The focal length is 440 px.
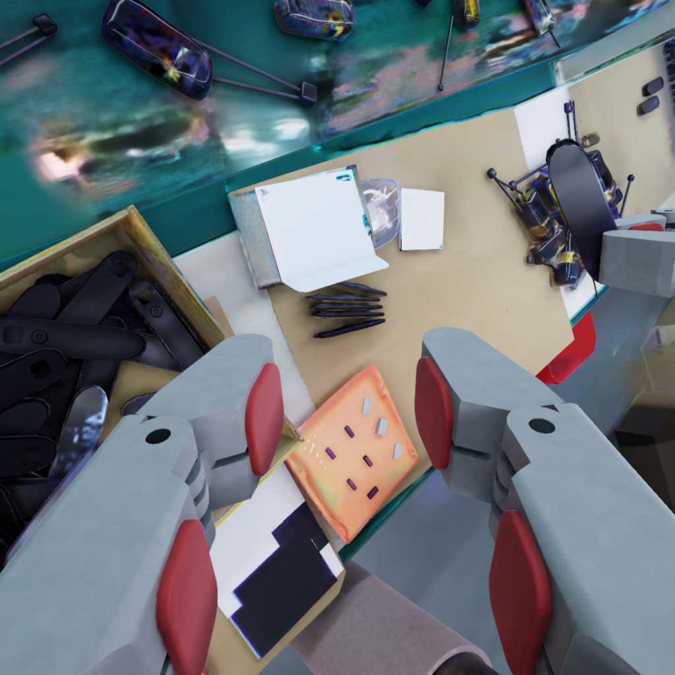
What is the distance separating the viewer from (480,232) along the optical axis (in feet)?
2.215

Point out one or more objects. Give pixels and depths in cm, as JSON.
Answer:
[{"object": "small orange tray", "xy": [348, 465], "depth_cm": 50.9}, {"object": "white box", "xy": [283, 240], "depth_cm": 41.5}]

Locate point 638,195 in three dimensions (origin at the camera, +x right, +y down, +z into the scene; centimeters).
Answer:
(66.6, -31.4, 97.6)

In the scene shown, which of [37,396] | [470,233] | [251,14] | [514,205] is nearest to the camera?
[37,396]

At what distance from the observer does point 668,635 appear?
0.064 metres

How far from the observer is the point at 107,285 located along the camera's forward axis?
358 millimetres

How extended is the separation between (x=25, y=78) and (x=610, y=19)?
111.7 cm

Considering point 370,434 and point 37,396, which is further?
point 370,434

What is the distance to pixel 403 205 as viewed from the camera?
58.0cm

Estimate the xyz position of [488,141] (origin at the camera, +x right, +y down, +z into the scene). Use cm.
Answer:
(23.5, -30.6, 68.8)

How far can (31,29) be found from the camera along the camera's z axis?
362 millimetres

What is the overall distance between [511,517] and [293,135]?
0.507 m

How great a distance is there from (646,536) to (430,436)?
0.223ft

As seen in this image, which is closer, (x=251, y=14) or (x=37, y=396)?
(x=37, y=396)

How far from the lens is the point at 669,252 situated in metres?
0.261

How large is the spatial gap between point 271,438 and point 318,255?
0.314 metres

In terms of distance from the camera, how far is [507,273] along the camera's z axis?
2.333 ft

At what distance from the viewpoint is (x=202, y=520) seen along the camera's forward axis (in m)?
0.121
